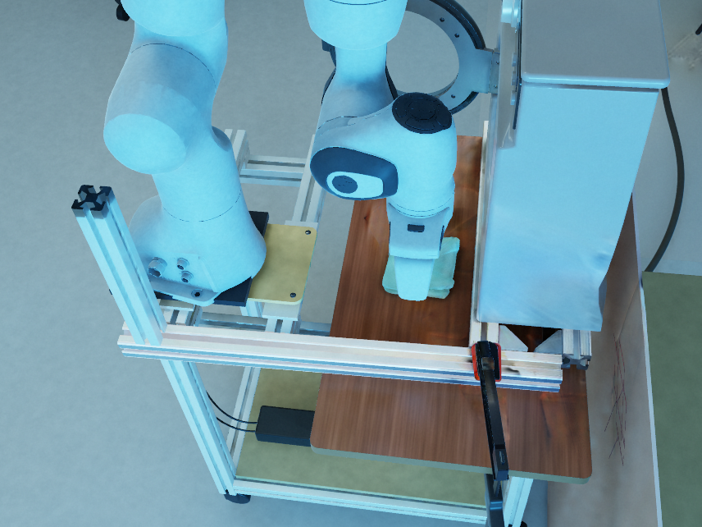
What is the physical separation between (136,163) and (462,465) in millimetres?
562

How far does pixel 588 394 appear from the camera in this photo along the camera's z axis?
139.3 cm

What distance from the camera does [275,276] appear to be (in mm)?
1237

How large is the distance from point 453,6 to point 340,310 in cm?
46.5

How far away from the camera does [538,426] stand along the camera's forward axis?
1.13m

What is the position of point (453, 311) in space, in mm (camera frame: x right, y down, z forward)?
(151, 71, 1247)

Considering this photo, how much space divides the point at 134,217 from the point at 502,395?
58.4 centimetres

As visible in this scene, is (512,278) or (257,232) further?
(257,232)

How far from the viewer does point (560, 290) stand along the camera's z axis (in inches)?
43.20

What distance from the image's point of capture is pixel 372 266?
1.31 metres

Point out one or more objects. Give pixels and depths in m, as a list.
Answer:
- grey washing machine (558, 75): 0.826 m
- washing machine dial (508, 2): 0.968 m

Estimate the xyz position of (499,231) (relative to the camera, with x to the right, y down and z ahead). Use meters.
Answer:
(0.179, -0.038, 1.018)

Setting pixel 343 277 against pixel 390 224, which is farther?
pixel 343 277

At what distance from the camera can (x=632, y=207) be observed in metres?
1.15

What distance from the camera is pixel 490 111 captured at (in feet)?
4.21

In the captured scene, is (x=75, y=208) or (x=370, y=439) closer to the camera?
(x=75, y=208)

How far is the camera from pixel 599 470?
124.3 centimetres

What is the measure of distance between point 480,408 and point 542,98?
0.47 metres
